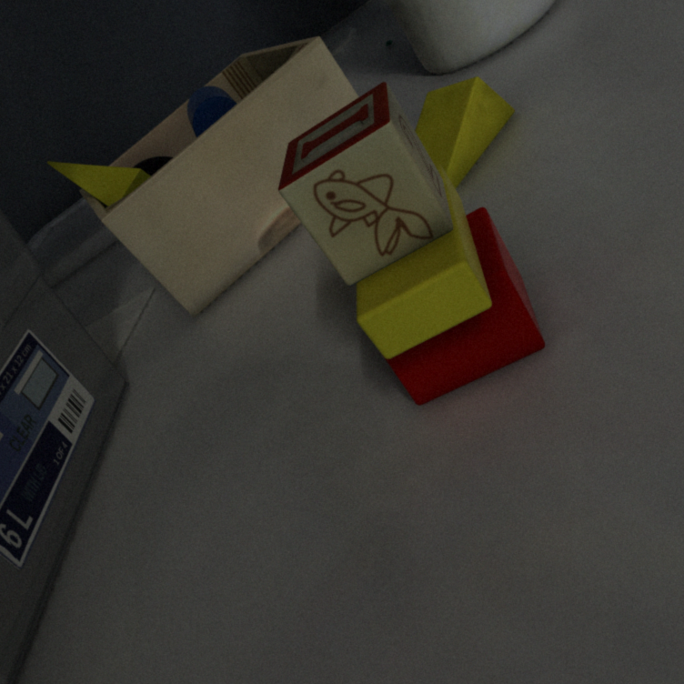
What is the depth value of the yellow rectangular wooden block @ (405, 316)?
About 6.3 in
What is the depth value of the spot at pixel (613, 675)?
About 4.4 in
What is the depth value of the letter block @ (373, 212)?
About 6.4 in
What is the depth value of the spot at pixel (648, 349)?
About 6.3 in
What is the depth value of the spot at pixel (377, 2)?
About 25.7 in
What is the depth value of the spot at pixel (480, 522)?
About 6.0 in
